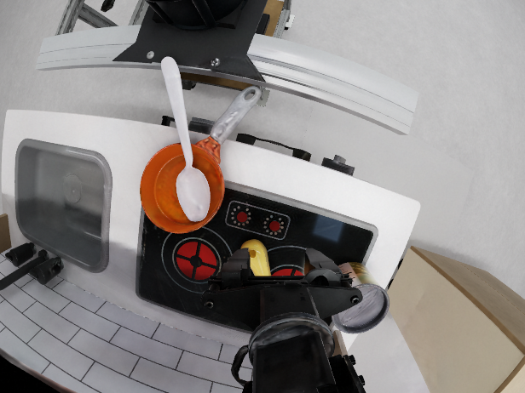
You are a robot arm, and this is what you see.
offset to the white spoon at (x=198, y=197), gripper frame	left 79 millimeters, up 47 millimeters, forward 54 millimeters
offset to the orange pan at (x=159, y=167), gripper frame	left 122 millimeters, up 81 millimeters, forward 59 millimeters
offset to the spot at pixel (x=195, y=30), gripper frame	left 74 millimeters, up 213 millimeters, forward 14 millimeters
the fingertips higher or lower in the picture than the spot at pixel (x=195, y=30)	lower
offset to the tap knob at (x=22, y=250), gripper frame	left 416 millimeters, down 29 millimeters, forward 60 millimeters
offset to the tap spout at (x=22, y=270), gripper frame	left 386 millimeters, down 51 millimeters, forward 30 millimeters
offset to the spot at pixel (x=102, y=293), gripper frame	left 261 millimeters, down 102 millimeters, forward 90 millimeters
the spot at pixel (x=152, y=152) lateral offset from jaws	left 136 millimeters
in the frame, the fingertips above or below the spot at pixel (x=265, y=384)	above
